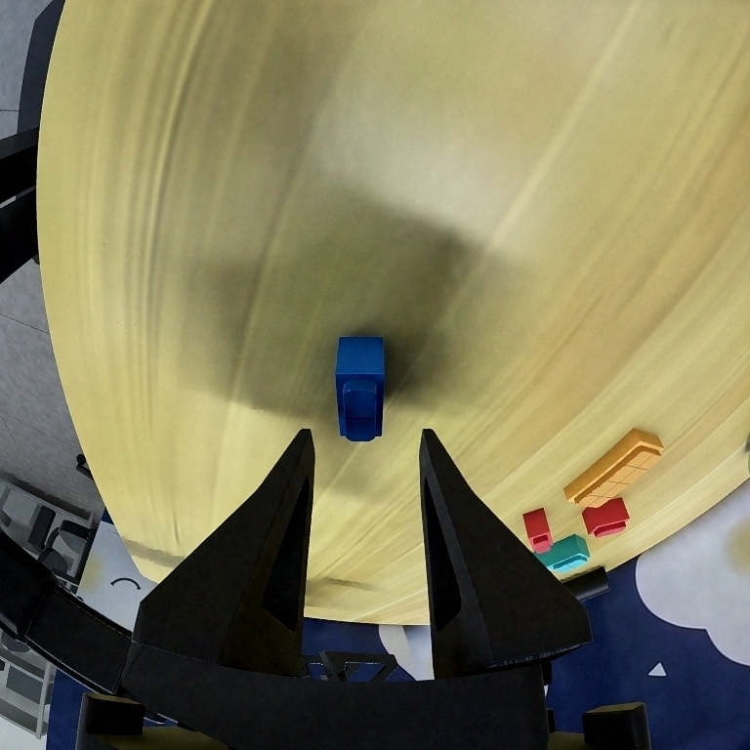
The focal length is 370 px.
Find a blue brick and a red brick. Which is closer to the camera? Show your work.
Blue brick: at (366, 400), depth ≈ 11.6 cm
Red brick: at (537, 518), depth ≈ 22.1 cm
Depths: 11.6 < 22.1
Answer: blue brick
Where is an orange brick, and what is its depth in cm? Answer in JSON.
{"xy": [584, 488], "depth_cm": 19.1}
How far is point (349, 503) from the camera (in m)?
0.21
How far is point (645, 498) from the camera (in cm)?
23.5
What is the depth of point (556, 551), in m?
0.27
